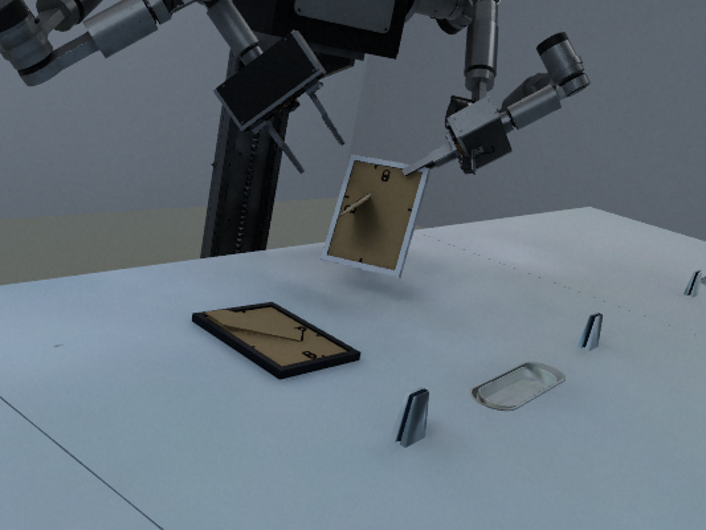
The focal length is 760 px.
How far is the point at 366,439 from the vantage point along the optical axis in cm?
87.5

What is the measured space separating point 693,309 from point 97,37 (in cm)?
136.3

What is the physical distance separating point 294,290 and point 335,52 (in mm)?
480

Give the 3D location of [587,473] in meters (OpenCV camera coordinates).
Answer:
(0.277, 0.246, 0.898)

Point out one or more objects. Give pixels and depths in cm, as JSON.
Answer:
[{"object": "tapered grey block", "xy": [417, 399], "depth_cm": 87.1}]

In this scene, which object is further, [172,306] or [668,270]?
[668,270]

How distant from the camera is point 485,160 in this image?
4.468 feet

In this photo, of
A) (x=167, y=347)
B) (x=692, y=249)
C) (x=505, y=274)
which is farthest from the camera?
(x=692, y=249)

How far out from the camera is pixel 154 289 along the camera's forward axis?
3.916 ft

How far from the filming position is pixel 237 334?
1064mm

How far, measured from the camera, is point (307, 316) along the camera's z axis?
1213 millimetres

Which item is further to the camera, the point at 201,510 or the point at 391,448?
the point at 391,448

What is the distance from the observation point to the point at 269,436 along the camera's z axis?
2.757 ft

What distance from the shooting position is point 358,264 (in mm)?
1325

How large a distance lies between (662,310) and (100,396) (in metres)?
1.253

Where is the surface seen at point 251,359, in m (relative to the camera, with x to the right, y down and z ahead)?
(-0.135, 0.125, 1.012)

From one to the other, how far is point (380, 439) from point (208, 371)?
0.779ft

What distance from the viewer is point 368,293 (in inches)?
54.30
